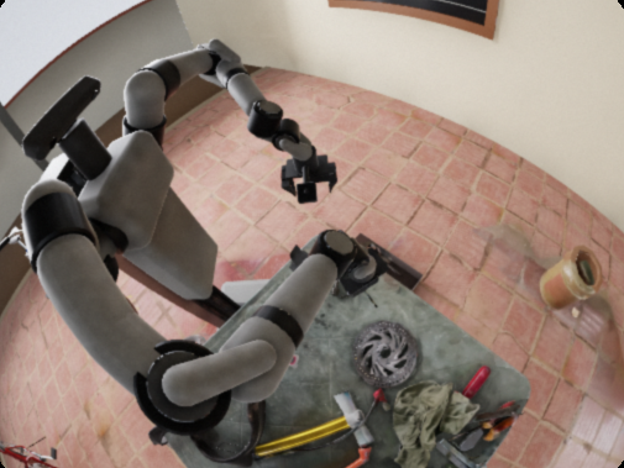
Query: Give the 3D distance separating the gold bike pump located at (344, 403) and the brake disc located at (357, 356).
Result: 4.7 inches
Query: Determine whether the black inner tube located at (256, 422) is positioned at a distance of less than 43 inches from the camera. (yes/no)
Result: Yes
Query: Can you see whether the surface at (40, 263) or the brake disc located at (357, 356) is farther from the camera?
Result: The brake disc located at (357, 356)
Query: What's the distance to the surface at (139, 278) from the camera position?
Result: 23.7 inches
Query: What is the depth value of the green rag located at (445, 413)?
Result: 16.9 inches
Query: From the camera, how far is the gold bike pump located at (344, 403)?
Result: 20.1 inches
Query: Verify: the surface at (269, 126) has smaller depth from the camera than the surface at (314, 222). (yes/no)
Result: Yes
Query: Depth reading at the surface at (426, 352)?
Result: 22.0 inches
